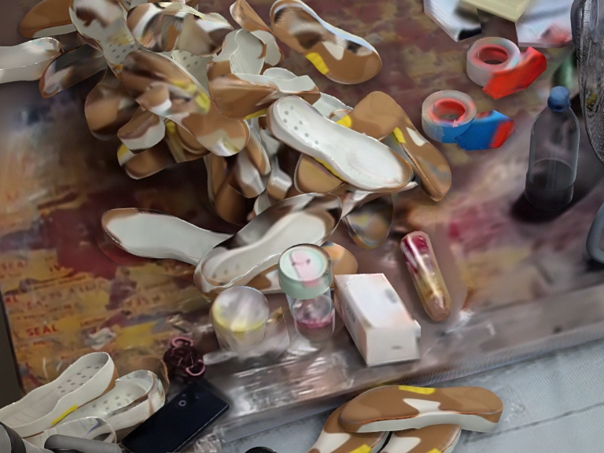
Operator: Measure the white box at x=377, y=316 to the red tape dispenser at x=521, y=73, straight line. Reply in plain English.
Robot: It's about 2.3 feet.
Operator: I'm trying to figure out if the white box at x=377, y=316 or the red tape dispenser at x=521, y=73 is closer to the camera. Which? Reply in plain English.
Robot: Should be the white box.
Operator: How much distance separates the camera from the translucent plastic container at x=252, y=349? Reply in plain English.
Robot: Roughly 10.3 feet.
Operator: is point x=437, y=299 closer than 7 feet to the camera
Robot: no
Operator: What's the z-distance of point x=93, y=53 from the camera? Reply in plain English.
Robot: Somewhere near 11.7 feet.
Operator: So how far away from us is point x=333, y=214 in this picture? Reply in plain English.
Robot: It's 10.7 feet away.
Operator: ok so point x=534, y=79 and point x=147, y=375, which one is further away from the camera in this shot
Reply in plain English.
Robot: Point x=534, y=79 sits farther back.
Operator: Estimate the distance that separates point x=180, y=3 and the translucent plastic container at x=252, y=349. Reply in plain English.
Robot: Straight line: 2.0 feet.
